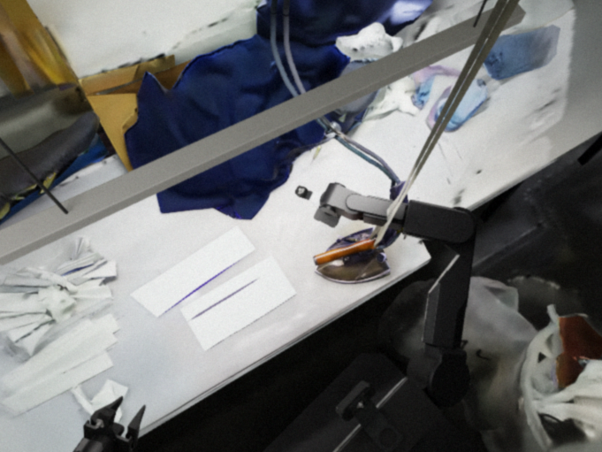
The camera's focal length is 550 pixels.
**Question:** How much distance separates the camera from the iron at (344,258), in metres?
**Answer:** 1.60

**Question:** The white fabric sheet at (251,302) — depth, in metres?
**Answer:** 1.59

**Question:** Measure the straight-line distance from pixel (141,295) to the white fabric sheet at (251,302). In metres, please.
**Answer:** 0.30

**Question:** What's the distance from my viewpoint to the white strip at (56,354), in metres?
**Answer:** 1.53

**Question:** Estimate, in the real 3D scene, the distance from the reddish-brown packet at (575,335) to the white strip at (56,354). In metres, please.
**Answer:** 1.57

